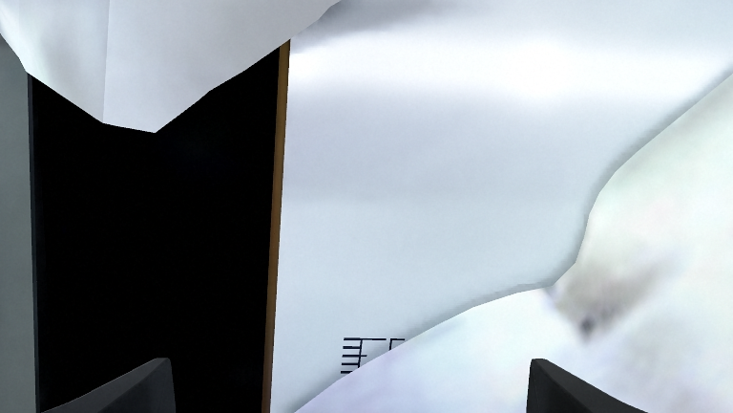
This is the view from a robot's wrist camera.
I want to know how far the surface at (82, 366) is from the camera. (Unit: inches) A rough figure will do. 44 inches
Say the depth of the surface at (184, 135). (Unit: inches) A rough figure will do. 40 inches
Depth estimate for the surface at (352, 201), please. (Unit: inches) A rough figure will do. 10 inches
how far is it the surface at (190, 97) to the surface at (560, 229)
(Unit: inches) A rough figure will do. 5 inches
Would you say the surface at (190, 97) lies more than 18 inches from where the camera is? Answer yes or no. no
